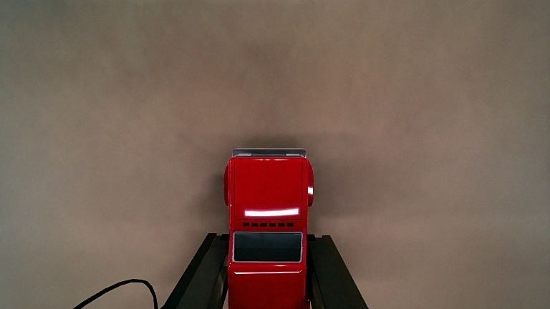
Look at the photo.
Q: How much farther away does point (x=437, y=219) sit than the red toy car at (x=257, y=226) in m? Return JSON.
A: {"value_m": 0.041}
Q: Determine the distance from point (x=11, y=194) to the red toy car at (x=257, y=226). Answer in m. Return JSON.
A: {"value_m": 0.181}
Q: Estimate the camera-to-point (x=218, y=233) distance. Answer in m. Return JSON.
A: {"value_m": 0.122}
